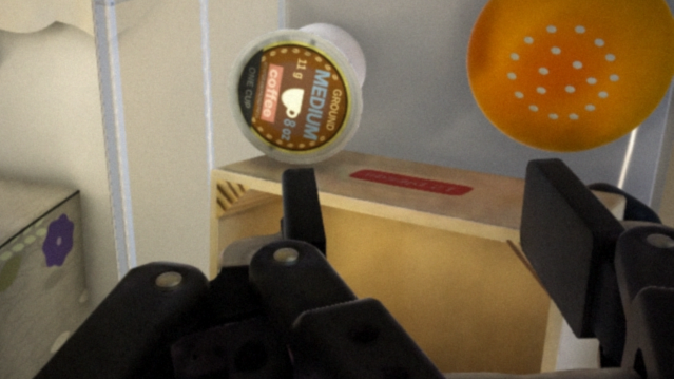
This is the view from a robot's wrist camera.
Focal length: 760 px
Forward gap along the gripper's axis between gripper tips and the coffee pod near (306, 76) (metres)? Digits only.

0.110

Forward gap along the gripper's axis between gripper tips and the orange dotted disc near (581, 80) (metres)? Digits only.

0.103

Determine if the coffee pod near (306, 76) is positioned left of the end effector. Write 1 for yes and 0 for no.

1

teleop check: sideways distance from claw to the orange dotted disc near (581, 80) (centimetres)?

right by 7.7

